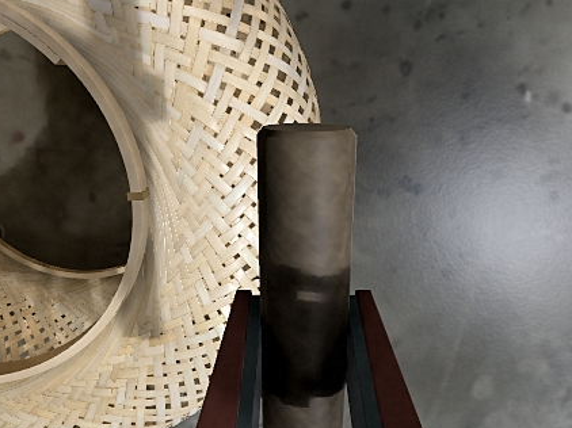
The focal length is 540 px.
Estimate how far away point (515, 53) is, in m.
0.51
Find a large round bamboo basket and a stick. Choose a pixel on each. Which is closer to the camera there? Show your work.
Large round bamboo basket: pixel (76, 0), depth ≈ 27.7 cm
Stick: pixel (300, 201), depth ≈ 12.1 cm
Comparison: 12.1 < 27.7
Answer: stick
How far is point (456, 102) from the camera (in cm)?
52.0
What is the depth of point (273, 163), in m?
0.12
